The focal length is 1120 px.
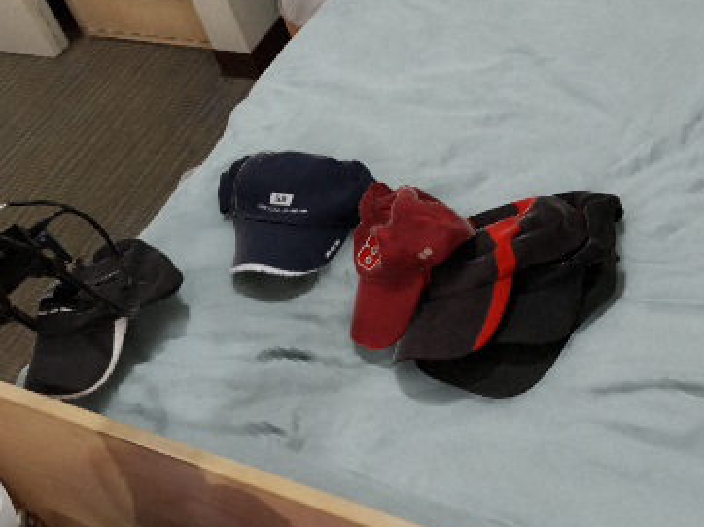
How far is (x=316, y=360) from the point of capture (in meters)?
1.322

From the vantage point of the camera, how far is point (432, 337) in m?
1.216

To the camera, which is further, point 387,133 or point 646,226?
point 387,133

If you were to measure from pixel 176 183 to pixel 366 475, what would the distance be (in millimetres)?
1866

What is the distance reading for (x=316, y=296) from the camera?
4.553ft

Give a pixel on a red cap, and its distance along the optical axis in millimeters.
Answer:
[386,230], 1252 millimeters

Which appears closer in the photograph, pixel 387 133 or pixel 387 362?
pixel 387 362

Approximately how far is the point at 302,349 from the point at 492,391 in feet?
0.797

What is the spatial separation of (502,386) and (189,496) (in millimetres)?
352

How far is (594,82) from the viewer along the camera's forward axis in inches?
60.64

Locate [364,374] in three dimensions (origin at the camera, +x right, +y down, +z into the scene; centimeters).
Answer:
(1.5, 12.8, 129.6)

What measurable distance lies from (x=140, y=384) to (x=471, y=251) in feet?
1.420

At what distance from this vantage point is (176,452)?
107.0 cm

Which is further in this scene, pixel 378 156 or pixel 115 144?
pixel 115 144

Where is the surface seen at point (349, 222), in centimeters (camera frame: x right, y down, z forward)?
(-0.3, -5.3, 144.0)

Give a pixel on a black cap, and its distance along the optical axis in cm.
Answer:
(456, 294), 123.5 cm

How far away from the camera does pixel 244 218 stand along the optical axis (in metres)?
1.485

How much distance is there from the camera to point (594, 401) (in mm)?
1176

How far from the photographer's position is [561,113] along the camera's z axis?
1509 millimetres
